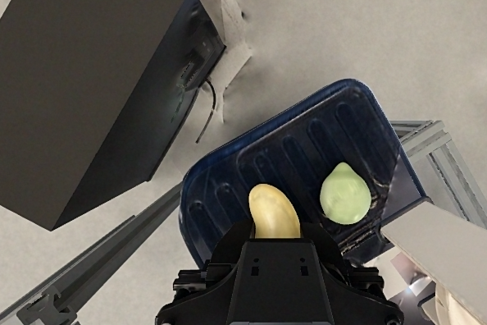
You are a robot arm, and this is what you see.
**From the tips of the fingers, how far is it to the light green fruit?**
about 0.050 m

